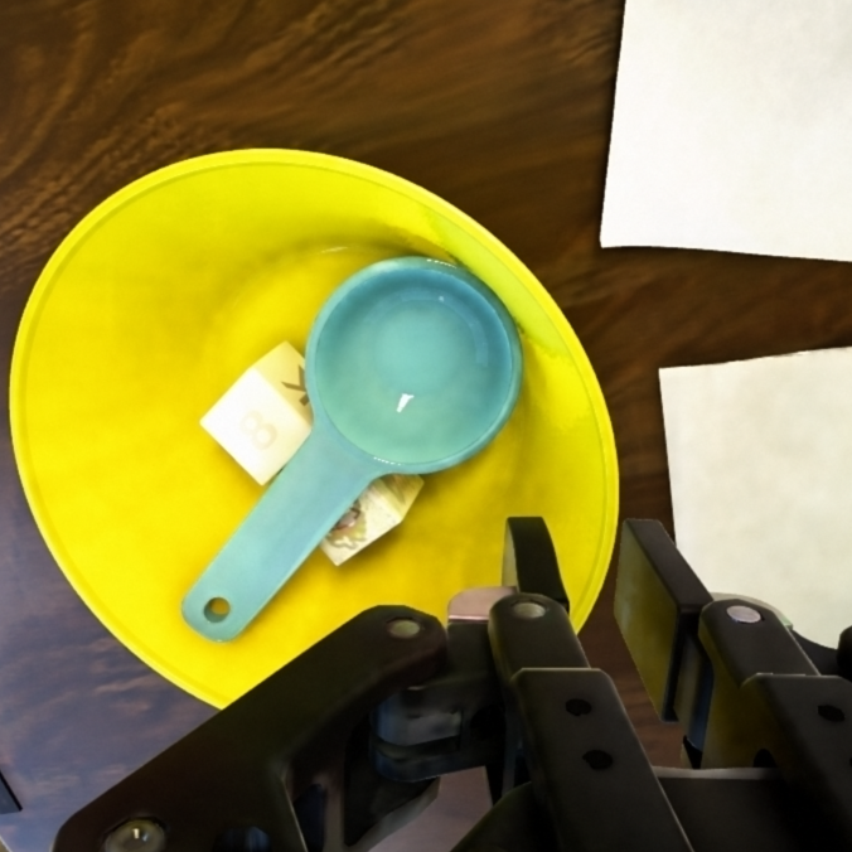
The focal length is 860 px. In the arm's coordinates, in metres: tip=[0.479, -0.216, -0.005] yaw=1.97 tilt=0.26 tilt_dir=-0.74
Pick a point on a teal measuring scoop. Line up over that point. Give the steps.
Teal measuring scoop: pixel (453, 361)
Where the gripper would land: (593, 456)
Error right in the image: about -0.048 m
Error up in the image: about 0.004 m
Image right, in the arm's axes = (cos(yaw), sin(yaw)) = (cos(1.97), sin(1.97)) = (-0.389, 0.921)
Image up, in the arm's axes = (-sin(yaw), cos(yaw)) = (-0.921, -0.389)
Move = error right * image right + error up * image up = -0.048 * (-0.389, 0.921) + 0.004 * (-0.921, -0.389) = (0.015, -0.046) m
New position = tip + move = (0.479, -0.216) + (0.015, -0.046) = (0.494, -0.262) m
Length of the move = sqrt(0.015^2 + (-0.046)^2) = 0.048 m
Already lined up (within 0.02 m)? 0.048 >= 0.02, so no
